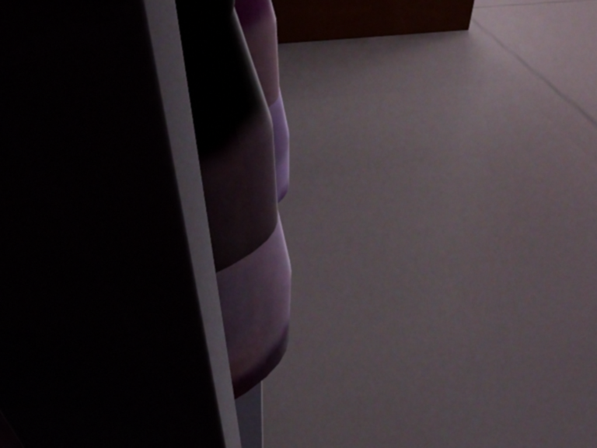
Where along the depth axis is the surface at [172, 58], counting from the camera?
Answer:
56 millimeters
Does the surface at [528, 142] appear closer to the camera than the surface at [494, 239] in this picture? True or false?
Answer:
false
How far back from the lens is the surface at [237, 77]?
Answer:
96 millimeters
